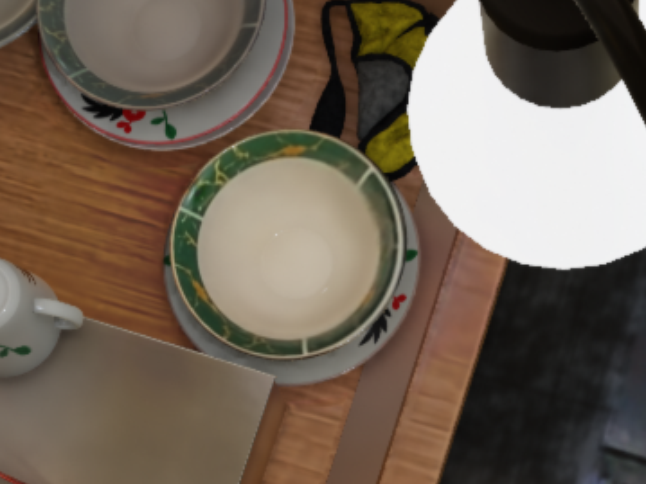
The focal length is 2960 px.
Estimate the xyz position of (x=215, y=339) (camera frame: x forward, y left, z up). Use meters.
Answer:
(2.217, 0.081, -0.073)

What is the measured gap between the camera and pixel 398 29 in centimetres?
226.9

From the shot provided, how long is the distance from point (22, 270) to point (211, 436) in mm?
181

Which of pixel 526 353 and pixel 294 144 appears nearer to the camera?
pixel 294 144

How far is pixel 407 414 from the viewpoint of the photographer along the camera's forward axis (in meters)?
2.222

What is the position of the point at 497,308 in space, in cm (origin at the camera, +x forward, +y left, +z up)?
(294.9, -17.4, -6.6)

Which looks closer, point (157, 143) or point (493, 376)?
point (157, 143)

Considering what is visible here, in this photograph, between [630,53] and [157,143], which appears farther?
[157,143]

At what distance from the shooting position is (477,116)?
79.5cm

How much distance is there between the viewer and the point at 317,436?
87.57 inches

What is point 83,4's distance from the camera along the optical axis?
227.0cm

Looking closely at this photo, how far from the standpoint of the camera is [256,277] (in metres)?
2.241

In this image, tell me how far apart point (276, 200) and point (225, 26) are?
14.1cm

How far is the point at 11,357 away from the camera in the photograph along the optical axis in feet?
6.980

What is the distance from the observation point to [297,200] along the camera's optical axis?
224.3 cm

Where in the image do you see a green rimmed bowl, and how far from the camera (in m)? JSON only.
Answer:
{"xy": [296, 249], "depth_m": 2.245}

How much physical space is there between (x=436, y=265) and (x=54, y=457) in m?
0.325

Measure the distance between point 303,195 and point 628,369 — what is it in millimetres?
768
